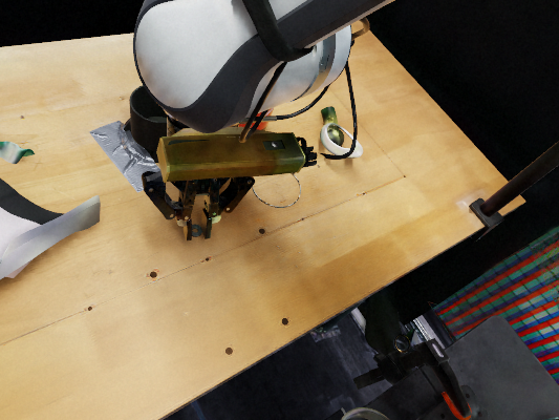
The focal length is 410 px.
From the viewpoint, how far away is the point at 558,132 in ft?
2.73

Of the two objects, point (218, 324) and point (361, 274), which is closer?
point (218, 324)

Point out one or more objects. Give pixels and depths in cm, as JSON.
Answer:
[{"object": "curved white shell", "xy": [20, 225], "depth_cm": 44.3}]

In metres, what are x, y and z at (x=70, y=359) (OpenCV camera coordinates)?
(-0.220, 0.157, 0.437)

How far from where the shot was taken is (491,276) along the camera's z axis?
3.897 ft

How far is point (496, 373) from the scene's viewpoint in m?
0.58

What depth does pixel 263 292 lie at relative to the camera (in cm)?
53.6

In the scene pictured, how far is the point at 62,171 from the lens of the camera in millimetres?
553

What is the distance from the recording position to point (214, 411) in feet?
4.02

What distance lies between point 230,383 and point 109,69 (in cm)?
98.2

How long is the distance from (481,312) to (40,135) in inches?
48.88

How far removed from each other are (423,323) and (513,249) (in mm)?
543

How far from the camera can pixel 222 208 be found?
1.719 ft

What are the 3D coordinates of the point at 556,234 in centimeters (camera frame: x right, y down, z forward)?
(68.4, 6.1, 100.3)

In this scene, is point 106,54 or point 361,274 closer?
point 361,274

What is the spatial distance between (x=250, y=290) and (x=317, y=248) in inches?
4.80

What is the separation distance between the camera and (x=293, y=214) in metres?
0.62

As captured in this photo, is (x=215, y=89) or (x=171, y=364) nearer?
(x=215, y=89)
